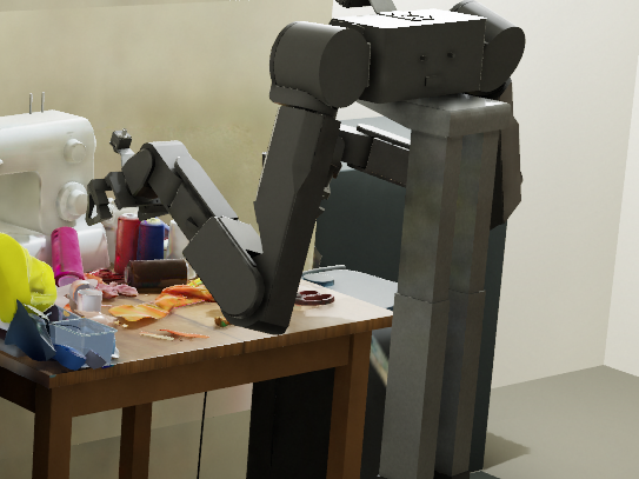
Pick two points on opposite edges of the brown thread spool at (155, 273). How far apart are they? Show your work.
True size ≈ 11.7 cm
Opposite edges: (125, 273), (189, 273)
Size in the image = 189 - 125 = 64 px
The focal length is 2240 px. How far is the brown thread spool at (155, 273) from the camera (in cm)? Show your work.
Depth = focal length × true size / size in the image = 2240 × 11.7 / 64 = 409.5 cm
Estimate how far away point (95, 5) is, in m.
4.355
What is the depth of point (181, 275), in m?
4.073
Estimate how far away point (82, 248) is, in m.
4.133
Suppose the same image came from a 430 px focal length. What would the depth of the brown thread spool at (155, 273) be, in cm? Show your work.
Depth = focal length × true size / size in the image = 430 × 11.7 / 64 = 78.6 cm
